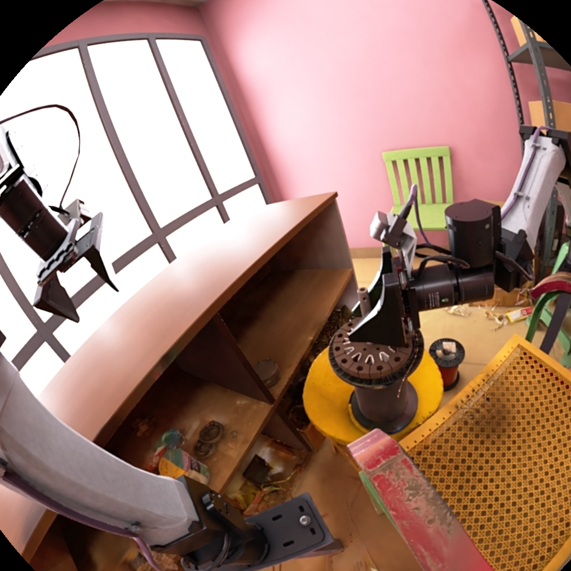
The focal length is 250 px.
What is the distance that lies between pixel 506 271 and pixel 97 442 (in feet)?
2.013

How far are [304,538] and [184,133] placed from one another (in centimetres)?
177.8

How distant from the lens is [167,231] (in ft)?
4.096

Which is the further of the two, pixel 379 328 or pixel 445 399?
pixel 445 399

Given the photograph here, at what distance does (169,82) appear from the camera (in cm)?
111.1

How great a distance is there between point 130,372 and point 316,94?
5.995 feet

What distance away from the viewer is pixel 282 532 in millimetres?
203

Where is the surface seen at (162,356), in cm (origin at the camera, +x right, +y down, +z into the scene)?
(-20.5, 11.2, 37.3)

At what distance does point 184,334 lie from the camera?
409 mm

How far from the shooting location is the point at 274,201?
2060mm

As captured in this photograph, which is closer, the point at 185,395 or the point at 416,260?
the point at 185,395

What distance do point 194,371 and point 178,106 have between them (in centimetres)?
149.3

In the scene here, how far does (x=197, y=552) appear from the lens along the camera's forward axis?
0.148 meters

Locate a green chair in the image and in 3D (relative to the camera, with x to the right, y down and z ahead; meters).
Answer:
[434, 222], at (0.775, -0.351, 1.149)

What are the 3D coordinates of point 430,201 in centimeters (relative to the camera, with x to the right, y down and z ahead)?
(91.4, -56.1, 138.1)

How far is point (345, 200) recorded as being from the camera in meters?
1.785

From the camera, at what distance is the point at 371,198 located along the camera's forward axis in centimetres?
166.8

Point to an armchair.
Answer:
[383, 469]
